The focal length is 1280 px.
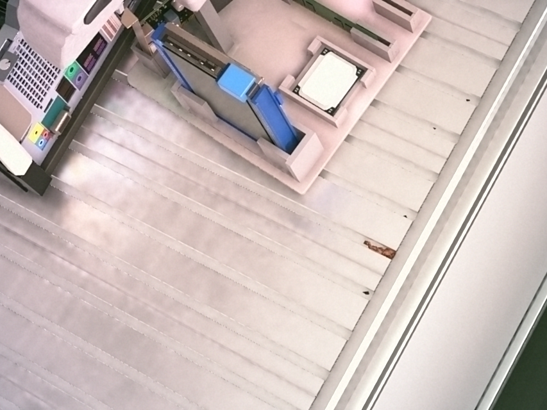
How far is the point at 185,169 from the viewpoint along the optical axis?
1.187 m

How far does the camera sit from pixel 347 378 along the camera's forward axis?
3.614 feet

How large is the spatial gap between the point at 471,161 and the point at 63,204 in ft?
1.248

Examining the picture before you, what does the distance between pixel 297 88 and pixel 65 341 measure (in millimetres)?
313

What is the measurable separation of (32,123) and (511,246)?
0.590 meters

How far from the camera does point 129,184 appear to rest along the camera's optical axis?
119.5cm

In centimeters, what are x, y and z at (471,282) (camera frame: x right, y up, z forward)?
(20.8, -8.1, 134.9)

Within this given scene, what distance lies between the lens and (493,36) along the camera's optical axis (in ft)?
3.809

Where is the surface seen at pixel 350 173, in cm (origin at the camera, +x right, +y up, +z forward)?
(6.9, 2.9, 114.9)

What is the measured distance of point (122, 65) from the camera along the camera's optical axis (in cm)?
123.7

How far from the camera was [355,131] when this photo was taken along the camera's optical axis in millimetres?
1161

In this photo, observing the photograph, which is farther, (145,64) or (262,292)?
(145,64)

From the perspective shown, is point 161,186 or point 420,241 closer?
point 420,241

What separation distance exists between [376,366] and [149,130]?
0.315m

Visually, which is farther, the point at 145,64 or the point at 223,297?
the point at 145,64

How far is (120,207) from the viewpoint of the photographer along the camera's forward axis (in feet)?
3.902

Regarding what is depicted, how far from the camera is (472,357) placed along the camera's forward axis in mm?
1563
